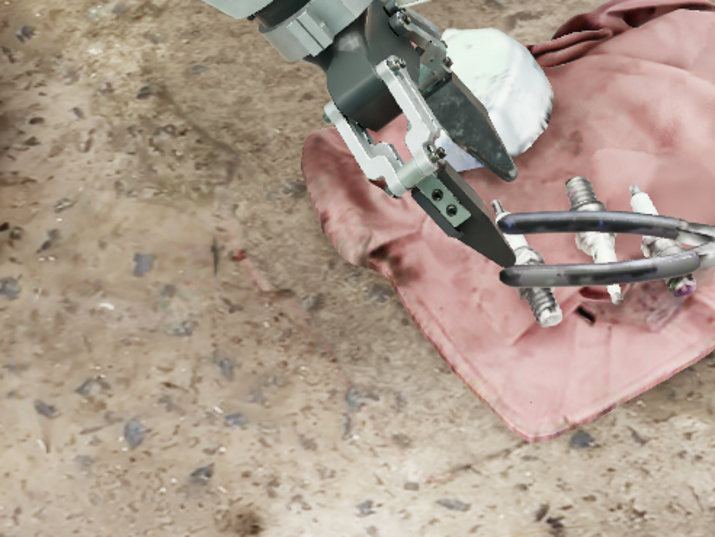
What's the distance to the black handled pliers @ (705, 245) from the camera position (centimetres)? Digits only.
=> 133
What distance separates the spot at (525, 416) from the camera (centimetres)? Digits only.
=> 140
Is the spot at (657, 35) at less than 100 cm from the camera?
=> No
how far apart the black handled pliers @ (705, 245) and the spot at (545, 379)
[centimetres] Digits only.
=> 13
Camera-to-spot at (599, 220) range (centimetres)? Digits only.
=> 136
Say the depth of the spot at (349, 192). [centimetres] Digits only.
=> 150
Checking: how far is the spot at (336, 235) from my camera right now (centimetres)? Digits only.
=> 149
